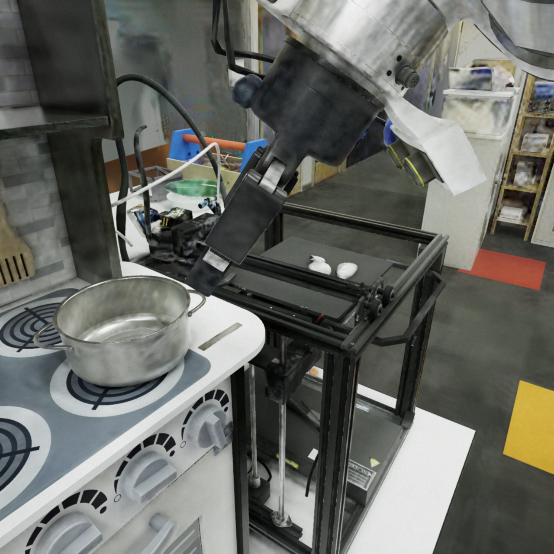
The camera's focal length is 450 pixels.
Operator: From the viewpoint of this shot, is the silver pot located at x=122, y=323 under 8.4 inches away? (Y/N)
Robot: N
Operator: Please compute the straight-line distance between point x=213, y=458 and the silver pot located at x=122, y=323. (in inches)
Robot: 6.7 inches
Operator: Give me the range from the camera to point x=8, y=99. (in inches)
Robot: 18.2 inches
